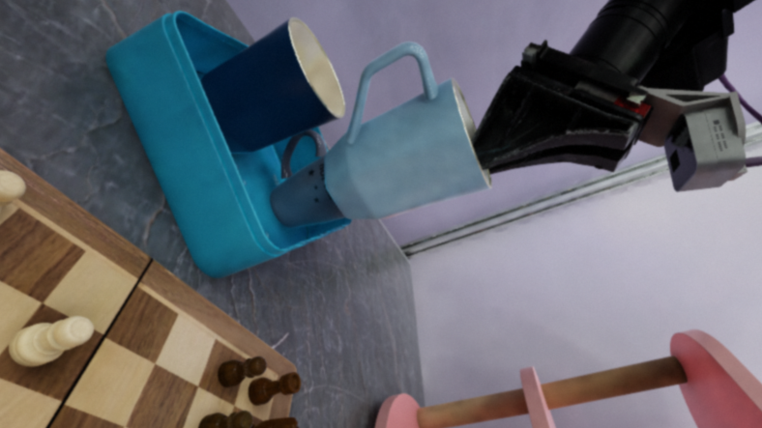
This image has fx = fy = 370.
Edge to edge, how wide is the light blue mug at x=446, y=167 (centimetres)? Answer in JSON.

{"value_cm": 11.6}

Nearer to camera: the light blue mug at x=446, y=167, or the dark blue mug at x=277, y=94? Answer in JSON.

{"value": "light blue mug"}

